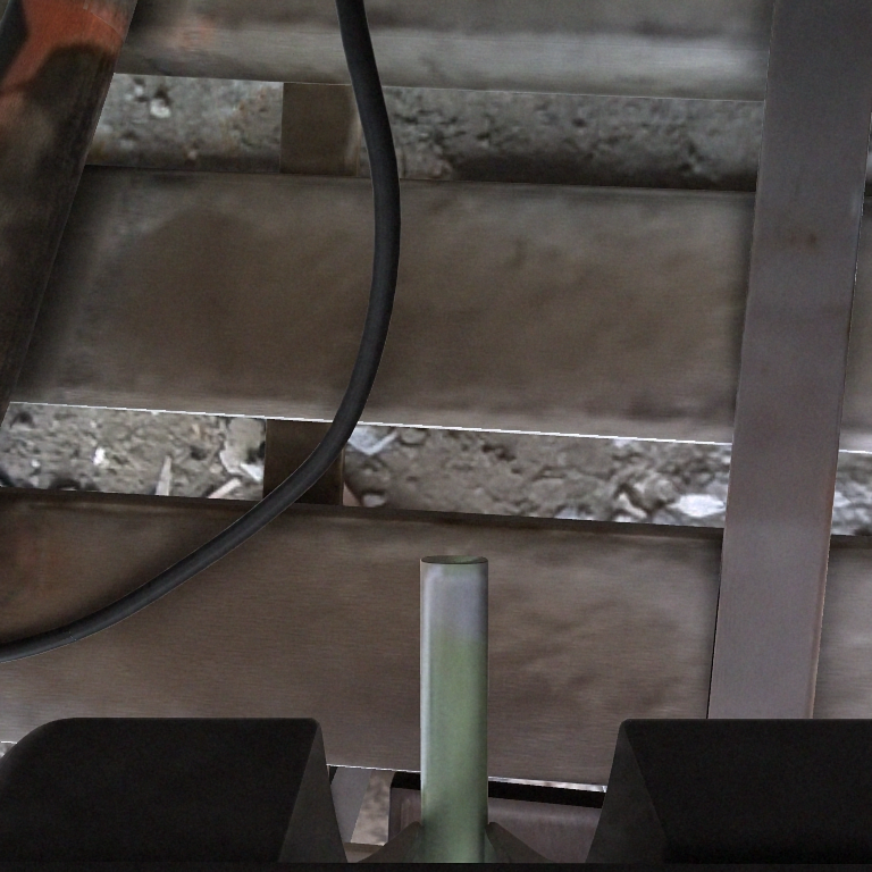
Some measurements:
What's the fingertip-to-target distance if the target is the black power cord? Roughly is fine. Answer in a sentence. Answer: That's about 11 cm.
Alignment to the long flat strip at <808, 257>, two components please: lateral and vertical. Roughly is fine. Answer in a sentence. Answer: The offset is 9 cm to the right and 10 cm up.
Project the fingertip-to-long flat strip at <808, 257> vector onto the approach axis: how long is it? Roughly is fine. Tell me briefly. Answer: 9 cm more.
